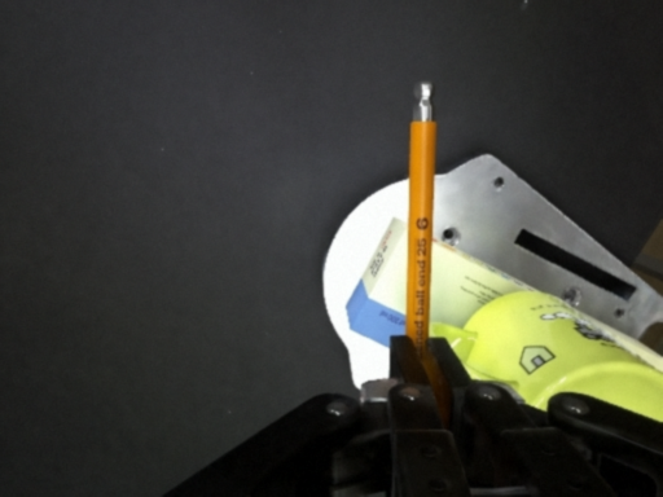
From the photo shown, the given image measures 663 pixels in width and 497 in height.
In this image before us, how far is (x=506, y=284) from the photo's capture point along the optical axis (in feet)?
1.021

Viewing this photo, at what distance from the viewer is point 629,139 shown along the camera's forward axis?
0.355 metres

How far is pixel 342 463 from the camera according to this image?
4.48 inches

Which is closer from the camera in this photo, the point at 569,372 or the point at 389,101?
the point at 569,372

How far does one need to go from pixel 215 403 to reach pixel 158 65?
248mm

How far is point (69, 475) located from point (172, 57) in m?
0.331

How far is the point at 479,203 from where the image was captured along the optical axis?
342 millimetres

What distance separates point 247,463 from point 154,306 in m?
0.298

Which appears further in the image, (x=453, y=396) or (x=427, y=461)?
(x=453, y=396)

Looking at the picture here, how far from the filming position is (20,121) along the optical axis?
0.339 m

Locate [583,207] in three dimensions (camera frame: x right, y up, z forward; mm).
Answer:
(181, 29, 366)

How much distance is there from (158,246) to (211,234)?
0.128 feet

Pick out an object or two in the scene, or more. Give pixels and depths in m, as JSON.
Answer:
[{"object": "orange hex key", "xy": [418, 190], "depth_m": 0.154}]

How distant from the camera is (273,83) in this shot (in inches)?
13.32

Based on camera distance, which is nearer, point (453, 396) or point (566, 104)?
point (453, 396)

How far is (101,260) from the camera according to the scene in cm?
36.3

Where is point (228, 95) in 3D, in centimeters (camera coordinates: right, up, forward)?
(-6.9, 10.2, 33.9)

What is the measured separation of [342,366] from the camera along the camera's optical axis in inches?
15.34
